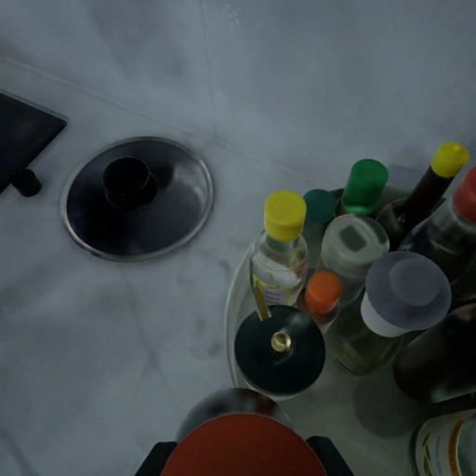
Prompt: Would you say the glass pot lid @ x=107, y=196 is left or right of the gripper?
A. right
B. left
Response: B

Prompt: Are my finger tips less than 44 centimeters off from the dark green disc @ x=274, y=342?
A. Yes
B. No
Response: A

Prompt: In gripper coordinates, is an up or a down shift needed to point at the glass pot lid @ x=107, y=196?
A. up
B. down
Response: B

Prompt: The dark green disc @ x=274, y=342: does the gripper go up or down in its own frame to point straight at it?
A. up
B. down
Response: B

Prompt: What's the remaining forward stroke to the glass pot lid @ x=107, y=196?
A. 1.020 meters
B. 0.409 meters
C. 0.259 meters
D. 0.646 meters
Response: B

